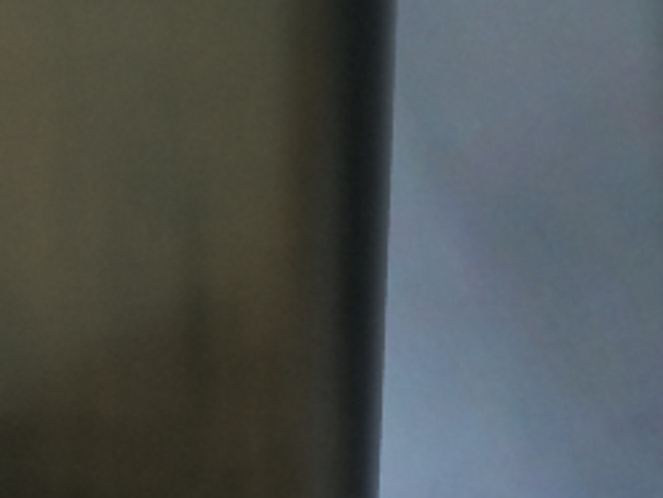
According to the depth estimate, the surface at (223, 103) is 10.2 centimeters from the camera.
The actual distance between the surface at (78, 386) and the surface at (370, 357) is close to 2.0 centimeters.
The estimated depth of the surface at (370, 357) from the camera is 11.4 centimeters.
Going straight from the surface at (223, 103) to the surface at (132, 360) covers 1.7 centimeters.
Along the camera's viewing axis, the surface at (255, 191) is 10.4 centimeters out.
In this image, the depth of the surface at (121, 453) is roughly 10.7 centimeters.
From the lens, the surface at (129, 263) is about 10.4 centimeters away.
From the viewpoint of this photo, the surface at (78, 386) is 10.6 centimeters away.
